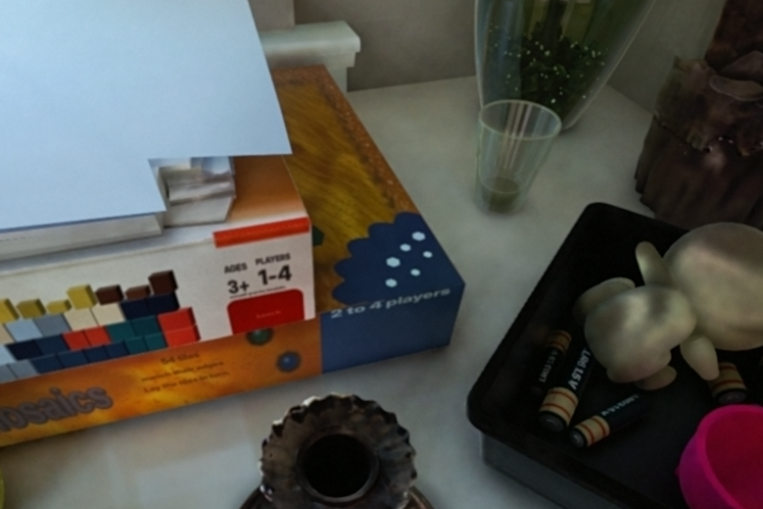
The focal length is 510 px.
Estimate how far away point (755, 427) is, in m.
0.22
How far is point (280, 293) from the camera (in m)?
0.21
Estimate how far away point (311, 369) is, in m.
0.26
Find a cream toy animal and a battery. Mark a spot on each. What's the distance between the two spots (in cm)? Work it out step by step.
Cream toy animal: pixel (700, 287), depth ≈ 23.1 cm
Battery: pixel (560, 337), depth ≈ 27.0 cm
Gap in the image plane ≈ 5.2 cm
Depth gap = 27.0 - 23.1 = 3.9 cm
Total distance = √(gap in the image plane² + depth gap²) = √(5.2² + 3.9²) = 6.5 cm
